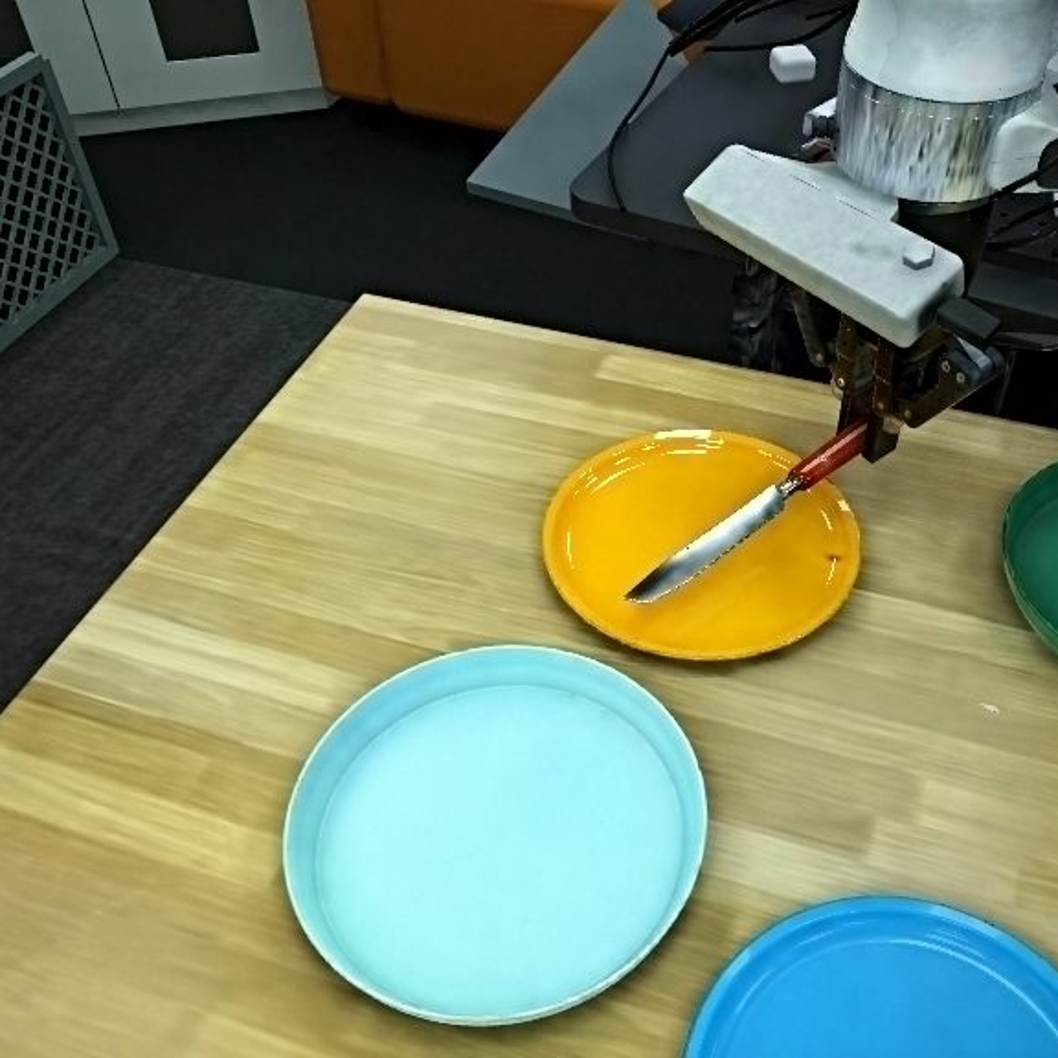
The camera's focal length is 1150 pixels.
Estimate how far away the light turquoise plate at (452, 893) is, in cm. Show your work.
Actual span ≈ 18.3 cm
Edge pixels: (349, 980), (642, 687)
Span in the image = √((642 − 349)² + (980 − 687)²) = 414 px
Depth = focal length × actual span / span in the image = 1150 × 18.3 / 414 = 50.8 cm
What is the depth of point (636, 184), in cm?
84.3
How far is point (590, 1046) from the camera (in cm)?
45.9
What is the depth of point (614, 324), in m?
2.03
